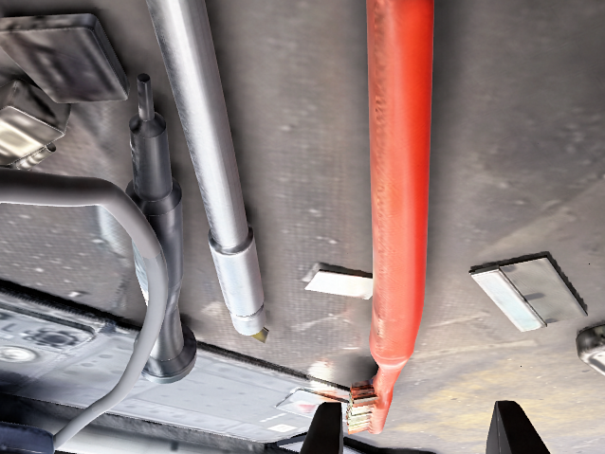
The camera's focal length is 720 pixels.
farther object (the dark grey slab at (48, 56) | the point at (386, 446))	point at (386, 446)
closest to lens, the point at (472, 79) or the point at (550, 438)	point at (472, 79)
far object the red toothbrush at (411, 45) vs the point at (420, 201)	point at (420, 201)
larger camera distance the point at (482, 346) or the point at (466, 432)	point at (466, 432)
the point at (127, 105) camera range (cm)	12.7
